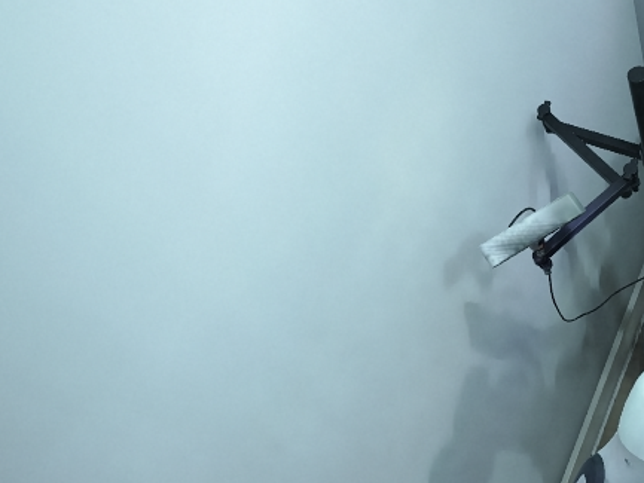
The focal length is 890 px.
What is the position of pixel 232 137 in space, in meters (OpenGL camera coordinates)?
(-0.096, 0.112, -0.970)

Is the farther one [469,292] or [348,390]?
[469,292]

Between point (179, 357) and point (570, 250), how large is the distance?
124.6 cm

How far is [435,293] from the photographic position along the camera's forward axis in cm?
146.4

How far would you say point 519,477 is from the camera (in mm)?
2055

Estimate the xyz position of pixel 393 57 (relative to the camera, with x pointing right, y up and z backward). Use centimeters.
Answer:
(9.6, 24.9, -119.8)

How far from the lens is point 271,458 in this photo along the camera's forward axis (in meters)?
1.174

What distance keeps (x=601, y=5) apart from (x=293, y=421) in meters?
1.134

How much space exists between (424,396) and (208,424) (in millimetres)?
565

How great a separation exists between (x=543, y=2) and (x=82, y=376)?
108.5cm

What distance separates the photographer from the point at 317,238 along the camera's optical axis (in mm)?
1147

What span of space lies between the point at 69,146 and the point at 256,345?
0.387 meters

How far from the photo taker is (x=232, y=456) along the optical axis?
1.102m

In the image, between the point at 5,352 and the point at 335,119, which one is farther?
the point at 335,119

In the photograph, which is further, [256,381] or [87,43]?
[256,381]

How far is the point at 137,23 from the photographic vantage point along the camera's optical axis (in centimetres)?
82.9

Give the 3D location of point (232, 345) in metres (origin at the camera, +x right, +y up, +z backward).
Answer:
(-0.104, -0.122, -1.052)

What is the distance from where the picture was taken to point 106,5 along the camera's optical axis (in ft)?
2.611

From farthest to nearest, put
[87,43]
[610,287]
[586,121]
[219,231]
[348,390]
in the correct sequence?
[610,287]
[586,121]
[348,390]
[219,231]
[87,43]

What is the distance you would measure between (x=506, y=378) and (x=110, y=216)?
1.177m

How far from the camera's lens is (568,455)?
7.745 feet

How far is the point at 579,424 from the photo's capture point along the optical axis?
2379mm

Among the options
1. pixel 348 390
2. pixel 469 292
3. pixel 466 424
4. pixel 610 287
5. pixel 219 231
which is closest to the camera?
pixel 219 231
